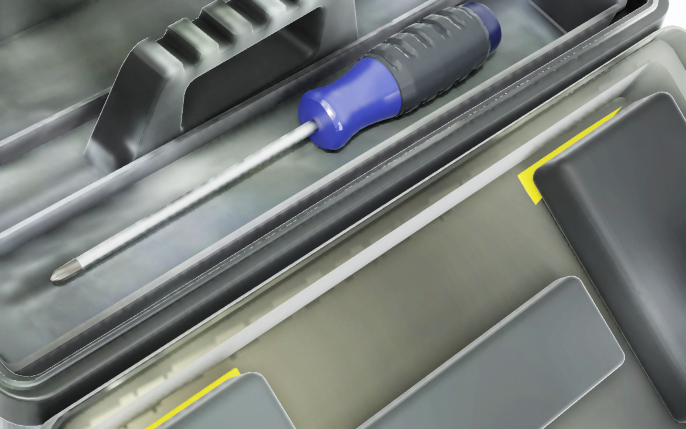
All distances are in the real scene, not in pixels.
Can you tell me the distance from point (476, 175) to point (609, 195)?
0.235 feet

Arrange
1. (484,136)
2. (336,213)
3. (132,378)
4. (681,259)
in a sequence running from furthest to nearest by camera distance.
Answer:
1. (681,259)
2. (484,136)
3. (336,213)
4. (132,378)

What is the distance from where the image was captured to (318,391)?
0.697 meters

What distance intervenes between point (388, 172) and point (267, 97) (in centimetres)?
8.8

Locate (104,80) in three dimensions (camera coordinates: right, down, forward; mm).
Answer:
(-110, -62, 755)

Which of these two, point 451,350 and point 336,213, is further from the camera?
point 451,350

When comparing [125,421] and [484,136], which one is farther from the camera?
[484,136]

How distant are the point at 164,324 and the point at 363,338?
0.119 metres

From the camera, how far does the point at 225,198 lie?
727 mm

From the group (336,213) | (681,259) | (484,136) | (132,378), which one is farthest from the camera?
(681,259)

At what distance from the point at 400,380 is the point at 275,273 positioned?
3.52 inches

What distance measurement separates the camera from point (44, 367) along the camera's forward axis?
0.629 m

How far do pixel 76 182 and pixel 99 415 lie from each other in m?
0.135

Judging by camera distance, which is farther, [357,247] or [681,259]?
[681,259]

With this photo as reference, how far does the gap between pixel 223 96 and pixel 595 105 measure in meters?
0.183

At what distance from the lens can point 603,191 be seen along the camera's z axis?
0.760 meters

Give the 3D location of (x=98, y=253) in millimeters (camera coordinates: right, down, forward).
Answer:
(-101, 16, 678)

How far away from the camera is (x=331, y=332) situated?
70.7cm

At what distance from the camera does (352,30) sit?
783mm

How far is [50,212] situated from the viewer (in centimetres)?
68.4

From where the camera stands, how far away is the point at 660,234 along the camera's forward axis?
30.39 inches

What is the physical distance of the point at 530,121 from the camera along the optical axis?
0.752 metres

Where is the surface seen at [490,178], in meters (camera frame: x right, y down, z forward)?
(0.068, -0.017, 0.760)
